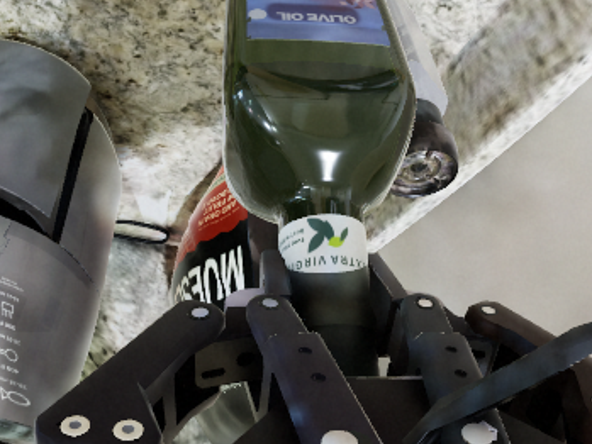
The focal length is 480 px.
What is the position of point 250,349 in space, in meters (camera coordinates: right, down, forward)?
(-0.011, 0.033, 0.120)

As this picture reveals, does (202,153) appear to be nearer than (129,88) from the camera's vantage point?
No

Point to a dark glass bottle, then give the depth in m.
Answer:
(318,109), 0.156 m

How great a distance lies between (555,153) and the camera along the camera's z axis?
320mm

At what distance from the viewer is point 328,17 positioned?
0.584 ft

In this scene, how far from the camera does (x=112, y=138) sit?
48.7cm

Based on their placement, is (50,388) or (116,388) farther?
(50,388)

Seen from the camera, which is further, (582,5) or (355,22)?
(582,5)

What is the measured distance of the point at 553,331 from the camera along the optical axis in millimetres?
294

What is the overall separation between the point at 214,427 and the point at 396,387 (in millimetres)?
494

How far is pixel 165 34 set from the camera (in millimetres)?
378

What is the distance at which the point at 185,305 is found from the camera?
0.118 m

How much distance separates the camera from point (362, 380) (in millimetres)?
100

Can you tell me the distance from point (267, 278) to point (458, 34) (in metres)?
0.346

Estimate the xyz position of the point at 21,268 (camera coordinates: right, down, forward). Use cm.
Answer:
(-19.2, 3.3, 29.9)

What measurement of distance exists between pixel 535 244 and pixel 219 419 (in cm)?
37.0

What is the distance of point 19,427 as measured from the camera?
0.288 metres

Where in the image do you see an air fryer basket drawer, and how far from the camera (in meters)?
[24, 104], 0.302 meters

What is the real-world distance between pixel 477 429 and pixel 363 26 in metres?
0.152
